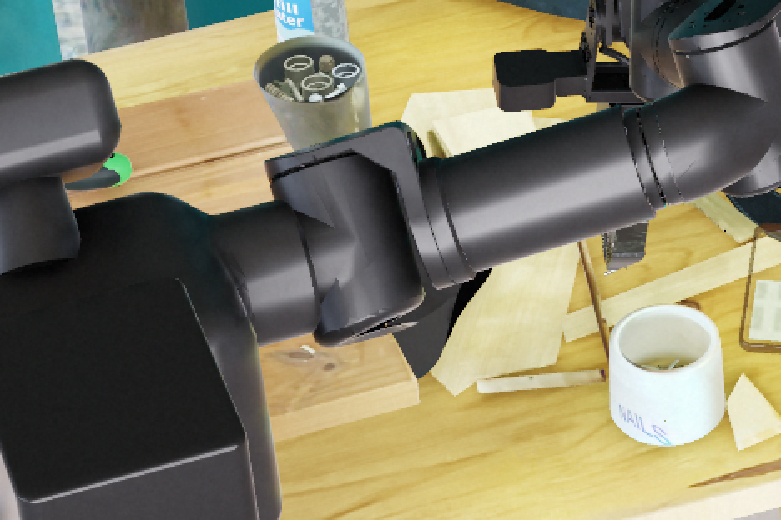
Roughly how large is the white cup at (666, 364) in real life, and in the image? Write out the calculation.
Real size ≈ 12.4 cm
Endpoints: (663, 303), (670, 444)
Size in pixels = √((670 - 663)² + (444 - 303)²) = 141 px
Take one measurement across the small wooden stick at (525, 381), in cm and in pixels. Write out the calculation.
Real size ≈ 11.3 cm
Endpoints: (477, 386), (605, 375)
Size in pixels = √((605 - 477)² + (386 - 375)²) = 128 px
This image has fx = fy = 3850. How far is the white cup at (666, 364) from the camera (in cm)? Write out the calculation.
Depth = focal length × real size / size in pixels = 3850 × 12.4 / 141 = 338.6 cm
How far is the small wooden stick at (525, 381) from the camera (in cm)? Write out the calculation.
Depth = focal length × real size / size in pixels = 3850 × 11.3 / 128 = 339.9 cm
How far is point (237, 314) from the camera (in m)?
2.636
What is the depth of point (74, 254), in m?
2.685
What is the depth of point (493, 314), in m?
3.484
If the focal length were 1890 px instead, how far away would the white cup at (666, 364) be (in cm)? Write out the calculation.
Depth = focal length × real size / size in pixels = 1890 × 12.4 / 141 = 166.2 cm
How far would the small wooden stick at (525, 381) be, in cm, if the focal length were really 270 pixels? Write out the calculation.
Depth = focal length × real size / size in pixels = 270 × 11.3 / 128 = 23.8 cm
